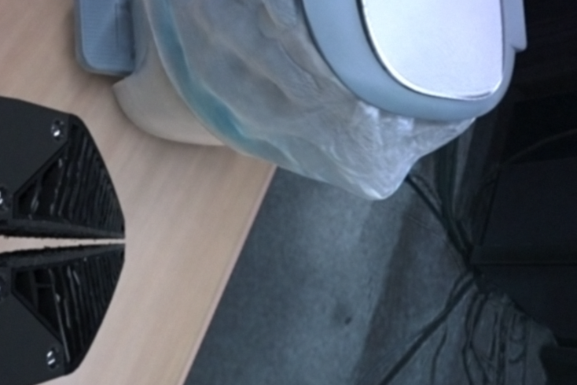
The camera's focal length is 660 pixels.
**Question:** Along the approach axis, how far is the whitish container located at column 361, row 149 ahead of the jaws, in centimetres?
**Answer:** 21.8 centimetres

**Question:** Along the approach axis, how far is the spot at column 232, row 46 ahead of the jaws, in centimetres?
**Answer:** 17.0 centimetres

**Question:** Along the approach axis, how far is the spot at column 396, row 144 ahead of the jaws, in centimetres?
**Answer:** 22.7 centimetres

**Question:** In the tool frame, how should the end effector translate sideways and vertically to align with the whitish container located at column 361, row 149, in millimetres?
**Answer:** right: 55 millimetres and up: 55 millimetres

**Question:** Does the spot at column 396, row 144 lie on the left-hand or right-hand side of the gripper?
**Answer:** right

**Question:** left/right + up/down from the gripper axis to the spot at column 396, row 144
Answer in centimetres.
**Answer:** right: 7.7 centimetres and up: 6.0 centimetres

